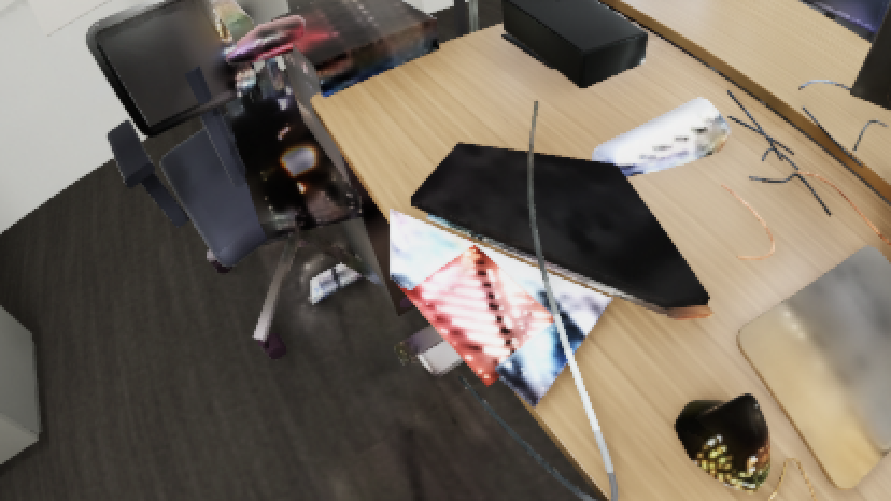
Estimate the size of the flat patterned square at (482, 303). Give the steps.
True size ≈ 9.8 cm
Opposite edges: (443, 339), (511, 277)
Size in pixels = sqrt((511 - 443)^2 + (339 - 277)^2) = 92 px
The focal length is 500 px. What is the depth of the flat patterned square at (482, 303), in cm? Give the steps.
Depth = focal length * true size / size in pixels = 500 * 9.8 / 92 = 53.3 cm
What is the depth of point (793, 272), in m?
0.532
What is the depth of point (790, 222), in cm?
58.2
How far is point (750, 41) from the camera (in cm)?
83.2
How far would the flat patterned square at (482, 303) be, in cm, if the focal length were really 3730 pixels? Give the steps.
Depth = focal length * true size / size in pixels = 3730 * 9.8 / 92 = 397.3 cm
